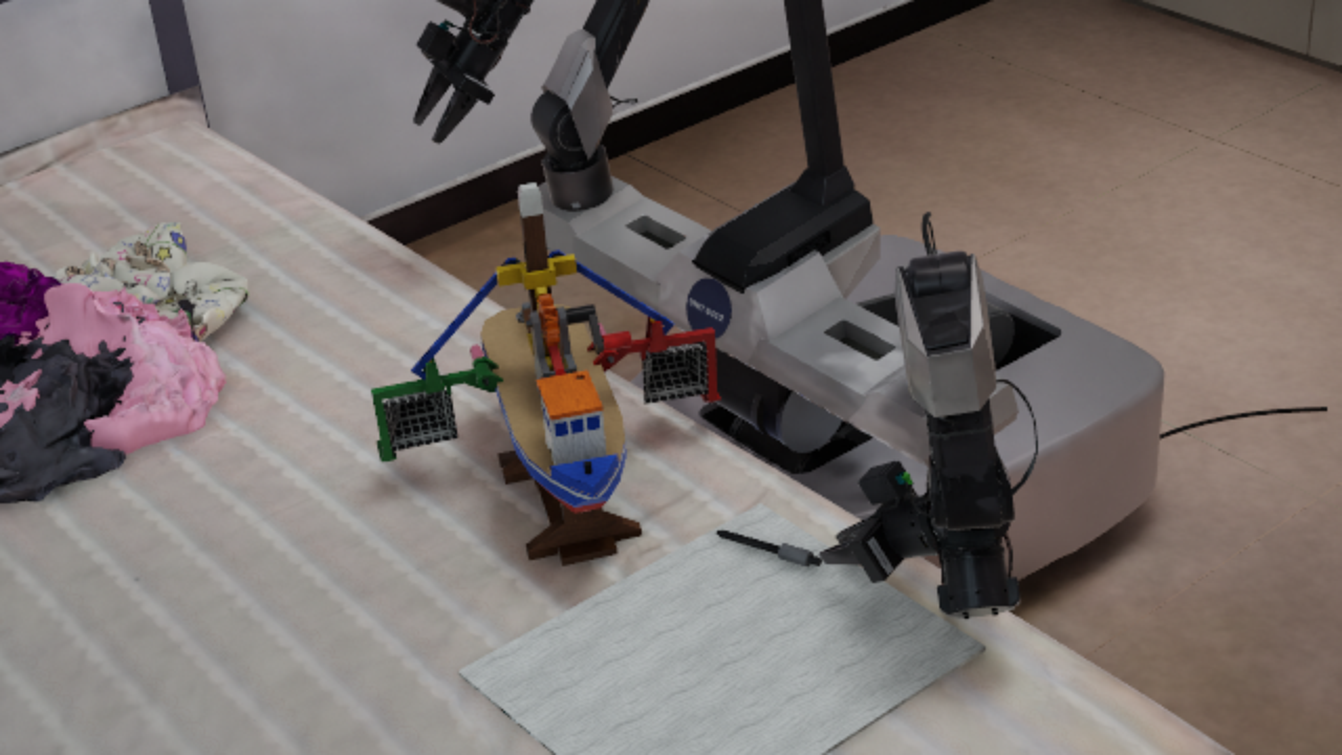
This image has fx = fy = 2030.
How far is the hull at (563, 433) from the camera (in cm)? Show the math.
Physical size ≈ 26.8 cm
Edges: (533, 312), (595, 559)
Size in the image = √((595 − 533)² + (559 − 312)²) = 255 px
Distance = focal length × physical size ÷ size in the image = 2030 × 26.8 ÷ 255 = 213.3 cm
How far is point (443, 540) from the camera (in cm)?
219.5
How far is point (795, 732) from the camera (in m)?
1.894
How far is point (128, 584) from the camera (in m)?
2.158
